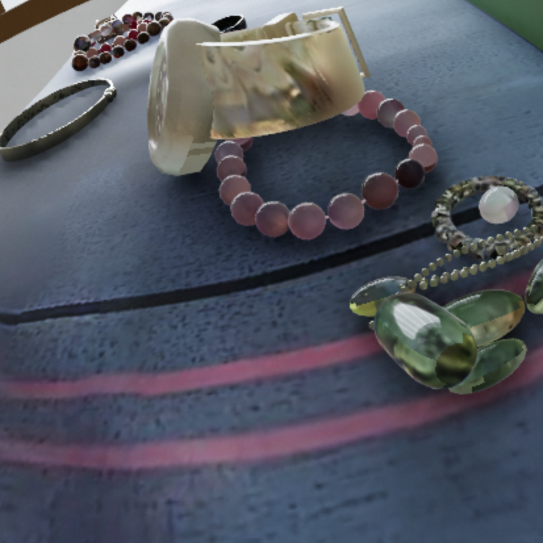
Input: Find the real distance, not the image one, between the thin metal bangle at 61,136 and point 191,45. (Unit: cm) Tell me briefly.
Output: Around 10.0 centimeters, point to point.
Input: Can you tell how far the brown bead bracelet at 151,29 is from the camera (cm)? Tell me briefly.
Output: It's roughly 26.1 centimeters from the lens.
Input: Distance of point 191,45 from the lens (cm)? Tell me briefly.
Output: Estimated at 10.5 centimeters.
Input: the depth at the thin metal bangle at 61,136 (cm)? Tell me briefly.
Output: I'd estimate 17.9 centimeters.
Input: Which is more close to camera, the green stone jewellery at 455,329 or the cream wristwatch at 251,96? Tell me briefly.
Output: The green stone jewellery sits closer.
